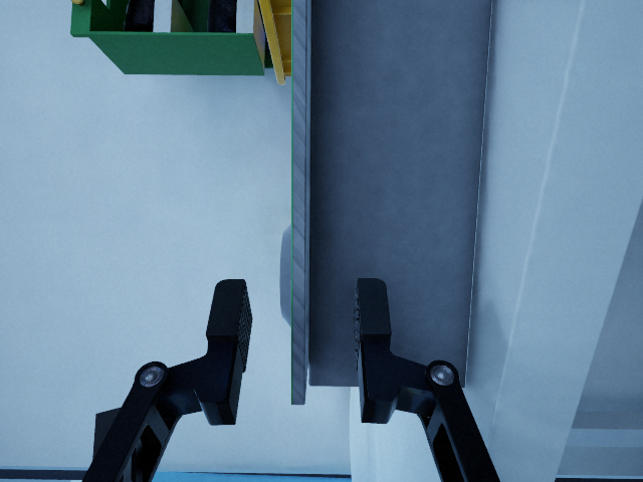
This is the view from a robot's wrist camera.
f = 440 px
Q1. How much distance separates the camera from the spot at pixel (498, 203) in cm?
A1. The spot at pixel (498, 203) lies at roughly 13.0 cm from the camera.

Q2. How much distance separates the camera from the spot at pixel (355, 251) in cm?
A2. The spot at pixel (355, 251) lies at roughly 14.7 cm from the camera.

Q3. How much distance separates the camera from the spot at pixel (626, 127) in cm?
A3. The spot at pixel (626, 127) lies at roughly 9.8 cm from the camera.

Q4. How much distance separates the camera from the spot at pixel (281, 124) in cm?
A4. The spot at pixel (281, 124) lies at roughly 61.8 cm from the camera.

Q5. How much distance separates the camera from the spot at pixel (9, 351) in cm?
A5. The spot at pixel (9, 351) lies at roughly 78.2 cm from the camera.

Q6. How much distance separates the camera from the spot at pixel (235, 316) in cm?
A6. The spot at pixel (235, 316) lies at roughly 11.0 cm from the camera.

Q7. How much is the distance from the spot at pixel (498, 203) to the spot at pixel (626, 127) in cm?
A7. The distance of the spot at pixel (498, 203) from the spot at pixel (626, 127) is about 3.8 cm.

Q8. Let me know the depth of the spot at pixel (55, 266). (in cm)
A8. The spot at pixel (55, 266) sits 71.3 cm from the camera.

